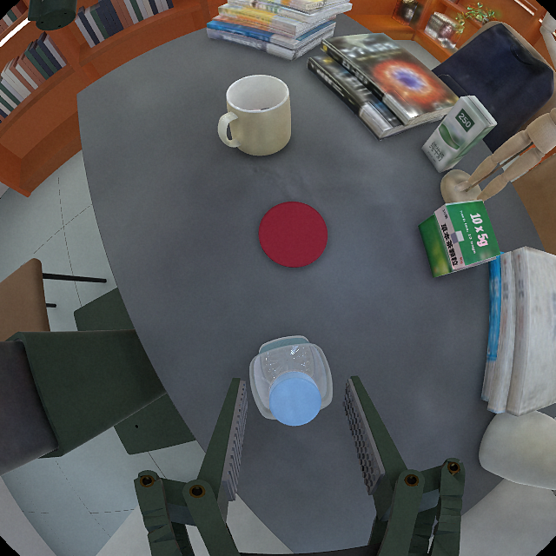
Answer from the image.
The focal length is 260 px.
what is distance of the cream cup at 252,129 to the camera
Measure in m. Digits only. 0.290
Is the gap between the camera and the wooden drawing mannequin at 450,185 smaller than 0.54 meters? Yes
